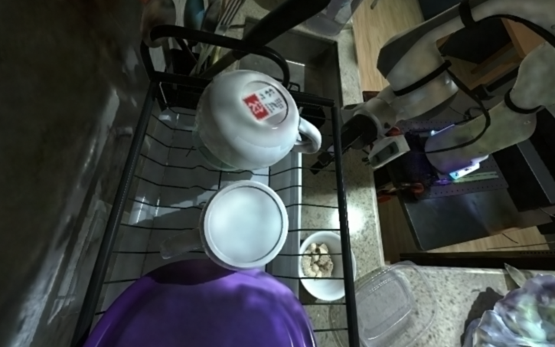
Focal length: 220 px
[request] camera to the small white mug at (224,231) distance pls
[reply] Looks like 0.178 m.
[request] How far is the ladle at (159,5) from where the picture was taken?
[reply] Maybe 0.206 m.
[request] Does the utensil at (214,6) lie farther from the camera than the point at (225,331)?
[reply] Yes.
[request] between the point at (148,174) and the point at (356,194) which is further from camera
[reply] the point at (356,194)
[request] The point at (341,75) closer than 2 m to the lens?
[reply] Yes.
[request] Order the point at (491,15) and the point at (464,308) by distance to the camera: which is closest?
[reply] Should be the point at (491,15).
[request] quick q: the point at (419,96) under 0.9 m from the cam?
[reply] Yes.
